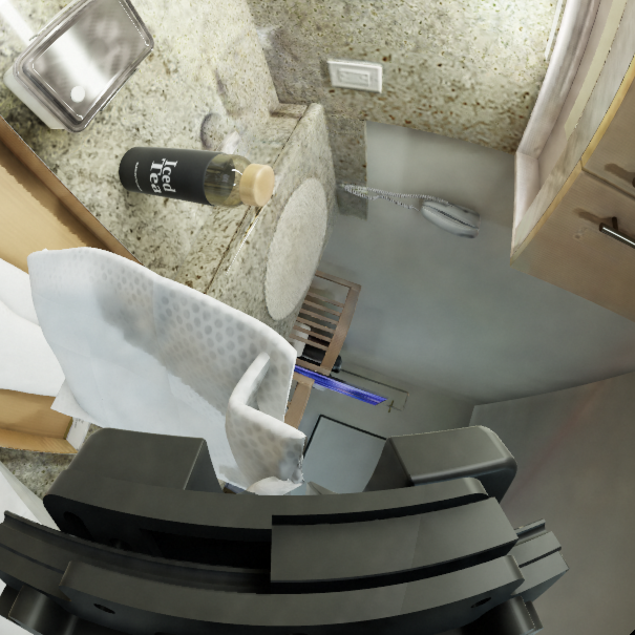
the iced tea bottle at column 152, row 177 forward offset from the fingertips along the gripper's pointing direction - 12.4 inches
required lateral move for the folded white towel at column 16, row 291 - left
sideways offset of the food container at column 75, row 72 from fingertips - left: 8.3 inches
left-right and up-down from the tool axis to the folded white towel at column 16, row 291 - left: 12.2 inches, up: 1.8 inches
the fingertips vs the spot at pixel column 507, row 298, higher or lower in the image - lower
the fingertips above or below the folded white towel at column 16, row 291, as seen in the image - below
